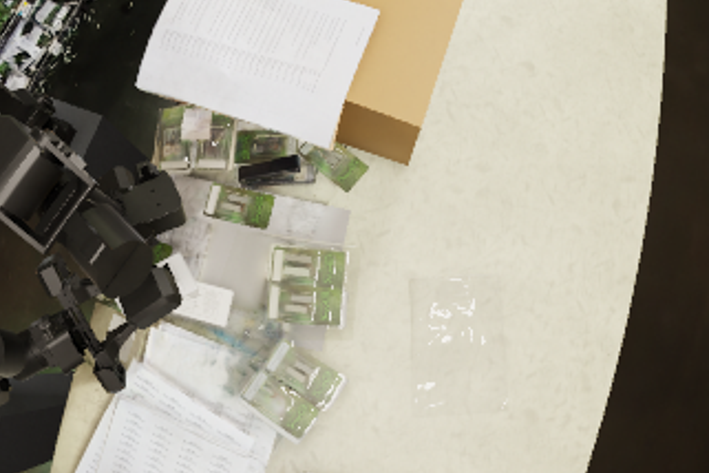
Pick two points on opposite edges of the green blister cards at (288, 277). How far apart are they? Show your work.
Physical size ≈ 14.1 cm
Edge pixels: (283, 335), (293, 236)
Size in pixels = √((293 - 283)² + (335 - 236)²) = 100 px
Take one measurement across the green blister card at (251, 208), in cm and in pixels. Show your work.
Physical size ≈ 8.6 cm
Edge pixels: (216, 200), (271, 213)
Size in pixels = √((271 - 216)² + (213 - 200)²) = 57 px
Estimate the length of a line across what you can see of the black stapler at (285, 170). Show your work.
Physical size ≈ 11.4 cm
Edge pixels: (238, 174), (313, 168)
Size in pixels = √((313 - 238)² + (174 - 168)²) = 75 px
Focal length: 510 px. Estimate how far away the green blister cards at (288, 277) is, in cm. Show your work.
Depth = focal length × physical size / size in pixels = 510 × 14.1 / 100 = 71.9 cm
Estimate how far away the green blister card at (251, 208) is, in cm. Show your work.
Depth = focal length × physical size / size in pixels = 510 × 8.6 / 57 = 76.9 cm
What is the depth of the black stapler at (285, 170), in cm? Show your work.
Depth = focal length × physical size / size in pixels = 510 × 11.4 / 75 = 77.5 cm
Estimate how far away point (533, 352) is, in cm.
74.5
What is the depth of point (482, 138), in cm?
82.3
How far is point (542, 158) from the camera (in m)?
0.825
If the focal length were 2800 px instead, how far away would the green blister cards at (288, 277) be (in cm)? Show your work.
Depth = focal length × physical size / size in pixels = 2800 × 14.1 / 100 = 394.8 cm
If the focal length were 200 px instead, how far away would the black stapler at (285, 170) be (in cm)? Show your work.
Depth = focal length × physical size / size in pixels = 200 × 11.4 / 75 = 30.4 cm
